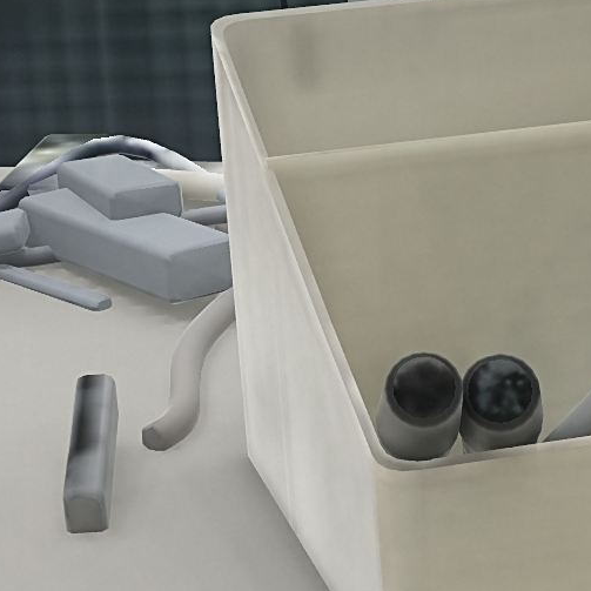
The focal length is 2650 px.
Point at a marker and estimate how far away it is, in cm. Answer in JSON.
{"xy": [431, 402], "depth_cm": 53.9}
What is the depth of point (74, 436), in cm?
70.2
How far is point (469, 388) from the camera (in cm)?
55.9
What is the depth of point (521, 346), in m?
0.682
